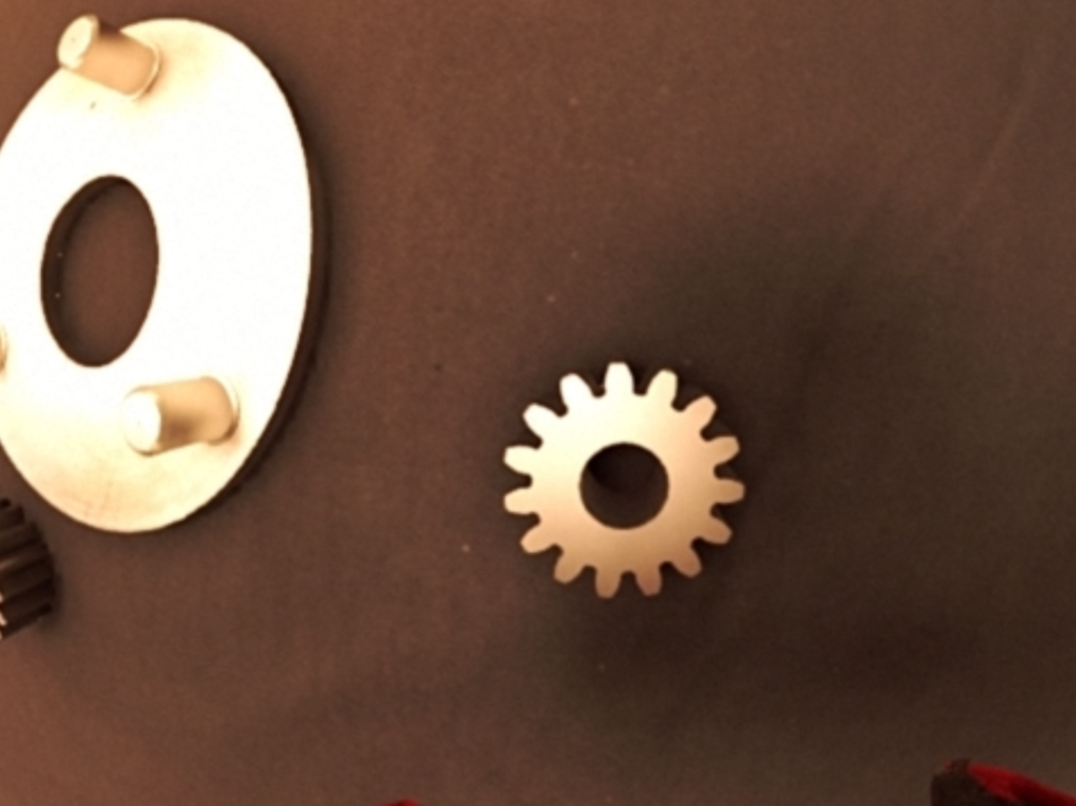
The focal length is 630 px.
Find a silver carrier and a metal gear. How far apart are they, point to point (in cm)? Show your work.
Silver carrier: at (259, 236), depth ≈ 12.2 cm
Metal gear: at (669, 528), depth ≈ 10.8 cm
Gap across the image ≈ 10.5 cm
Depth gap = 12.2 - 10.8 = 1.4 cm
Total distance = √(gap across the image² + depth gap²) = √(10.5² + 1.4²) = 10.6 cm
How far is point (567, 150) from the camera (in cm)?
12.5
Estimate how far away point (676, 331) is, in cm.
12.9
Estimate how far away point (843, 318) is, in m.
0.127
